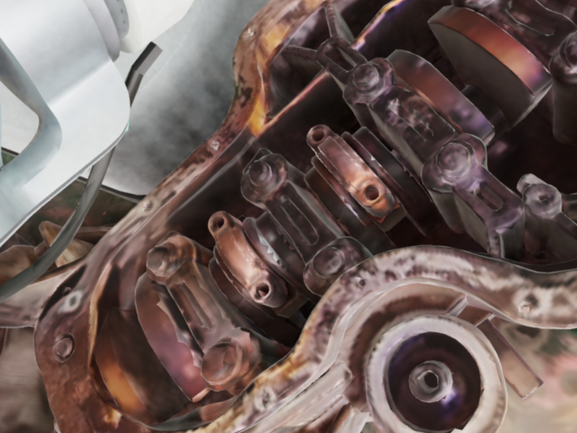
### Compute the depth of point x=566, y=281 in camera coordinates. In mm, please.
252

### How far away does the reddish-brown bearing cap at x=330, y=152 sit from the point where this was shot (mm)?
323

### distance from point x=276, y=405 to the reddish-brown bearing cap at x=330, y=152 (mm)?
146

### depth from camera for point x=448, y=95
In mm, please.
307

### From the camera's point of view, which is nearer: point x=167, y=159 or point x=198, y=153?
point x=198, y=153

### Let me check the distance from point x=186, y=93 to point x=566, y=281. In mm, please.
374

